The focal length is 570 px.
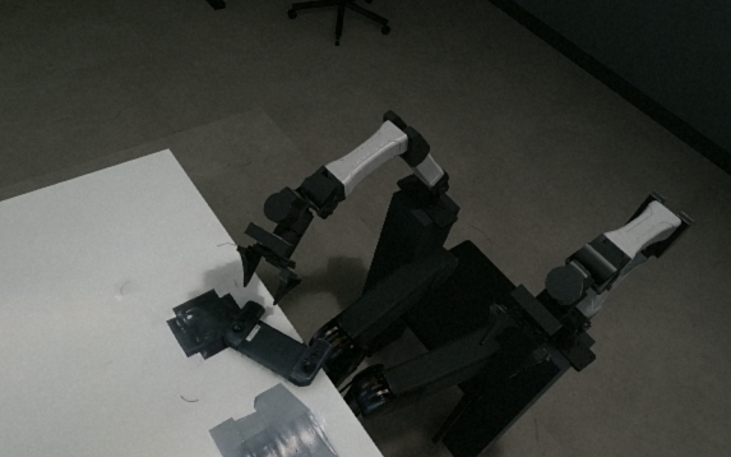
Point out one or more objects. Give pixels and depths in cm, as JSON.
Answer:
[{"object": "black controller", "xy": [302, 365], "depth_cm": 121.0}]

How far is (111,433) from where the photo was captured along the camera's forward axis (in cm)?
107.9

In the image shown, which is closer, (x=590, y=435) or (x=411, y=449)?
(x=411, y=449)

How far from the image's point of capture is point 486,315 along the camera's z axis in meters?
1.782

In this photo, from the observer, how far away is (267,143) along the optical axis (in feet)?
9.021

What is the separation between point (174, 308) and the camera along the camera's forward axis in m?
1.267

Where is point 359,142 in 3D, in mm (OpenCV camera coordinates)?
(-33, -438, 2873)

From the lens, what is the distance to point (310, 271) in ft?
7.608

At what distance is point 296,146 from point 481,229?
97.6cm

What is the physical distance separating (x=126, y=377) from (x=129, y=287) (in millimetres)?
217

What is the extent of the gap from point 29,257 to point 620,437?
6.588 ft

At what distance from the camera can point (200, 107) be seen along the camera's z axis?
2.829 metres

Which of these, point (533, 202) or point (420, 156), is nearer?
point (420, 156)

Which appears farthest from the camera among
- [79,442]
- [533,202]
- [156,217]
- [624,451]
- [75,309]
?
[533,202]

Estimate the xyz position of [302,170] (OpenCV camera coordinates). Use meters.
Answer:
(-0.296, -0.275, 2.677)

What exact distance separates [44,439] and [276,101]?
2189 mm

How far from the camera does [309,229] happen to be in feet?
8.063

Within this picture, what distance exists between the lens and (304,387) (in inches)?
47.45
